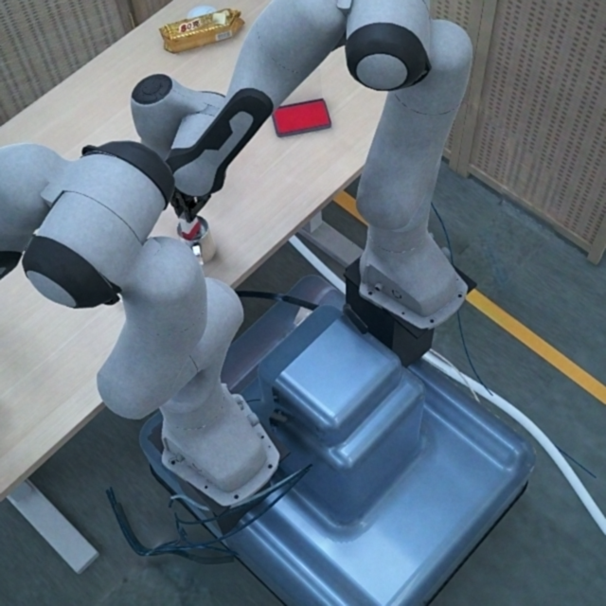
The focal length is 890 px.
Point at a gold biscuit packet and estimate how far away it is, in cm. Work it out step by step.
Location: (219, 25)
Edge pixels: (162, 41), (243, 19)
Size in the image = √((243 - 162)² + (41 - 19)²) = 84 px
Real size ≈ 20.0 cm
Depth = focal length × real size / size in the image = 890 × 20.0 / 84 = 211.9 cm
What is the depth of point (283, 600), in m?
1.997
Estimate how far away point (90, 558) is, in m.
2.229
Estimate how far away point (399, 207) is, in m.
1.422
